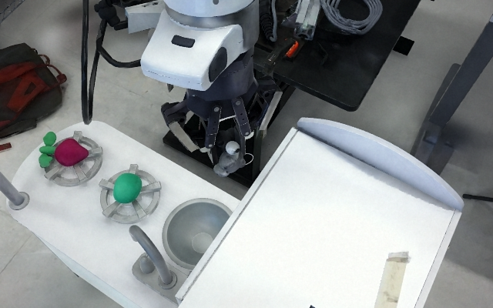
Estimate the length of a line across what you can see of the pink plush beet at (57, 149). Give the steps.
Actual span ≈ 11.3 cm
Edges: (39, 149), (87, 149)
Span in the image = 87 − 39 = 48 px
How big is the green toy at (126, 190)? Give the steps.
Actual span ≈ 6.9 cm
Edges: (122, 203), (132, 173)
Span in the image = √((132 − 122)² + (203 − 173)²) = 32 px
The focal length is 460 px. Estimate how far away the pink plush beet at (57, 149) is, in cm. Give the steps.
Depth = focal length × actual span / span in the image = 460 × 11.3 / 48 = 108.3 cm
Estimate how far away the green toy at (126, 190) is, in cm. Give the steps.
Depth = focal length × actual span / span in the image = 460 × 6.9 / 32 = 99.2 cm
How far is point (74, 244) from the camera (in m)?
0.98
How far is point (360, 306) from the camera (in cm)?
54.6
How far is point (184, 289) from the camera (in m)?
0.55
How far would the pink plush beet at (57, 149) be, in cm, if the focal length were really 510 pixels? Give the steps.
Depth = focal length × actual span / span in the image = 510 × 11.3 / 48 = 120.1 cm
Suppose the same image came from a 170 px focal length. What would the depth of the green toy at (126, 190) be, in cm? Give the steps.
Depth = focal length × actual span / span in the image = 170 × 6.9 / 32 = 36.7 cm
